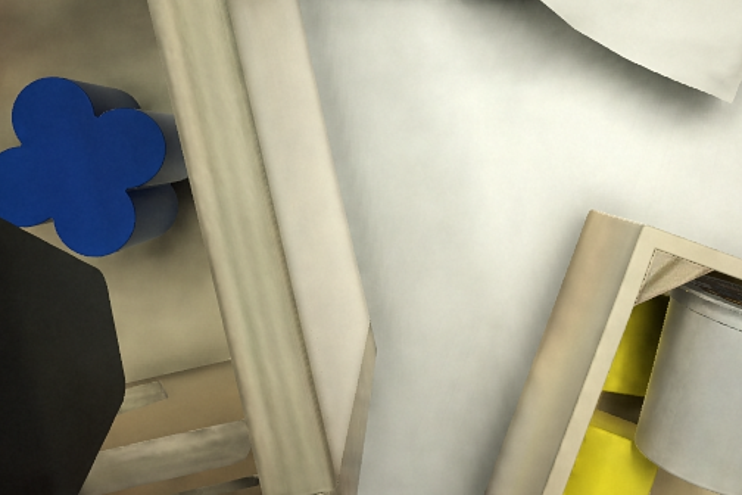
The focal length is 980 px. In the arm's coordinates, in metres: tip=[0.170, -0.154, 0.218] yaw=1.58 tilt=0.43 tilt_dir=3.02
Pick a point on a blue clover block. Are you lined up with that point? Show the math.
Blue clover block: at (86, 131)
Going straight down, the gripper lands at: (410, 199)
Error right in the image ≈ -0.073 m
Error up in the image ≈ 0.018 m
Image right, in the arm's axes = (cos(yaw), sin(yaw)) = (cos(1.58), sin(1.58)) = (-0.009, 1.000)
Image up, in the arm's axes = (-sin(yaw), cos(yaw)) = (-1.000, -0.009)
Move = error right × image right + error up × image up = -0.073 × (-0.009, 1.000) + 0.018 × (-1.000, -0.009) = (-0.017, -0.073) m
Target = tip + move = (0.170, -0.154) + (-0.017, -0.073) = (0.153, -0.227) m
Distance to move = √((-0.017)² + (-0.073)²) = 0.075 m
Lined up (within 0.02 m)? 0.075 ≥ 0.02, so no
